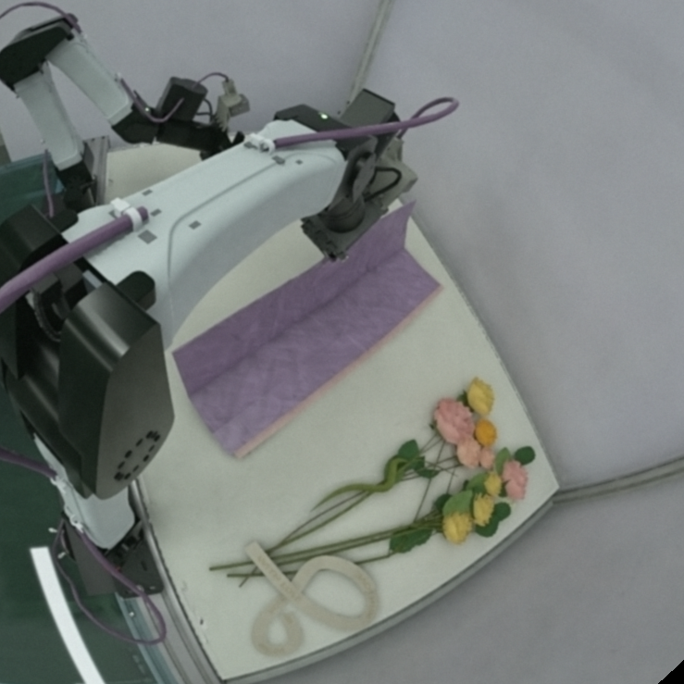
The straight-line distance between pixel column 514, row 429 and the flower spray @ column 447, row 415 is 7.9 inches.
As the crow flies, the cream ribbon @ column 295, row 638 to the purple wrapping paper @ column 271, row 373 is 16.6 inches.
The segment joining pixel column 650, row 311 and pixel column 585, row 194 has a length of 8.7 inches.
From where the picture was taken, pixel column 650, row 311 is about 16.5 inches away.
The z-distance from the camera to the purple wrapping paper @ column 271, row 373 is 21.8 inches.
